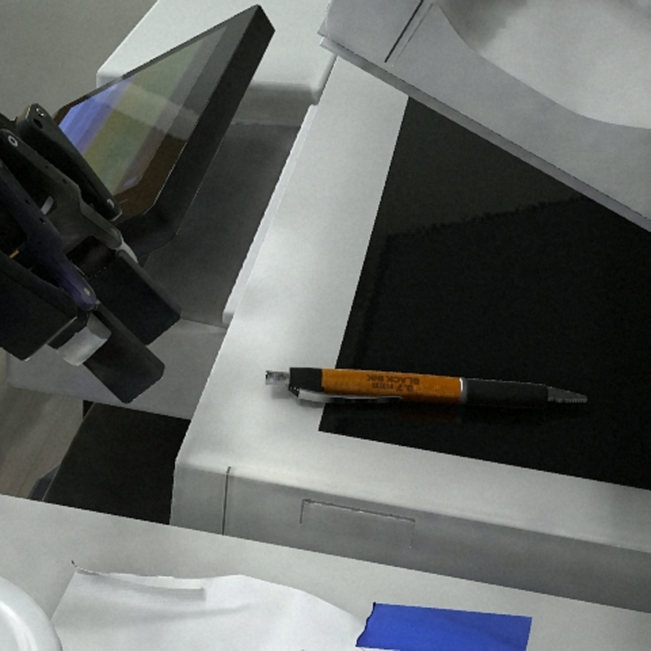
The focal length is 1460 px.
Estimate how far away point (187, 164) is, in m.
0.73
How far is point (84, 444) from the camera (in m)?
0.91
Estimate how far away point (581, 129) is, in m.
0.48
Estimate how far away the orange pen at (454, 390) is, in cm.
63.4
